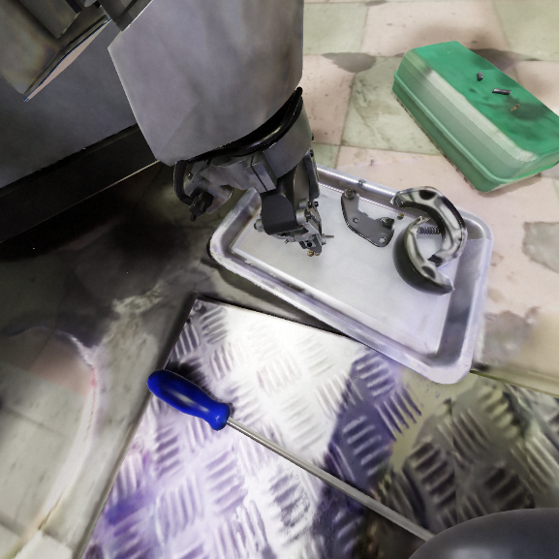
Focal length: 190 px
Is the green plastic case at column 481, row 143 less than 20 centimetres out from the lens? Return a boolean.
False

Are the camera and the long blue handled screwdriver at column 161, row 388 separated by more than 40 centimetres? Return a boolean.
False

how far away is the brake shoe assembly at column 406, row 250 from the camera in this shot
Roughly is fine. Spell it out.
Twenty-three centimetres

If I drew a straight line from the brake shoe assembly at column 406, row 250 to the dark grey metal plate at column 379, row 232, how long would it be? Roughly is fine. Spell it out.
Four centimetres

